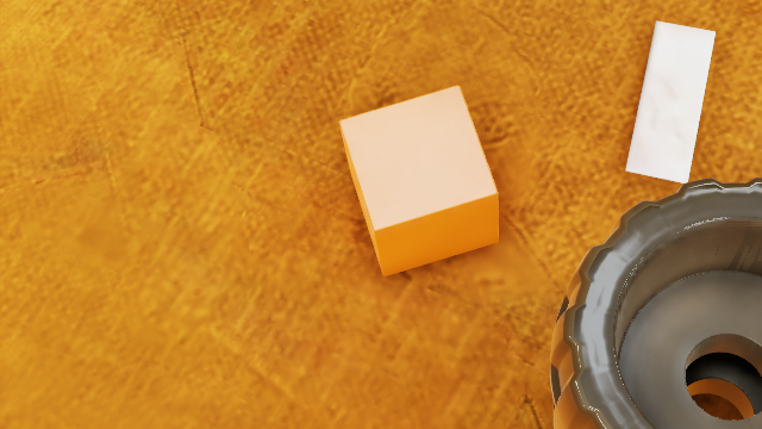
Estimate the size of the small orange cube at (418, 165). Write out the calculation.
True span ≈ 3.4 cm
Endpoints: (399, 102), (446, 257)
Apparent span = sqrt((446 - 399)^2 + (257 - 102)^2) = 162 px
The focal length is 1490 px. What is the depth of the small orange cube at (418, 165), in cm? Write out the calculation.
Distance = focal length * true span / apparent span = 1490 * 3.4 / 162 = 31.3 cm
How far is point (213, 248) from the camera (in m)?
0.316
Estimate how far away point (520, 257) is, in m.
0.310
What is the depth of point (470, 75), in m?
0.328
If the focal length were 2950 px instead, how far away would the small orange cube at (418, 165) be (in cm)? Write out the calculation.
Distance = focal length * true span / apparent span = 2950 * 3.4 / 162 = 61.9 cm
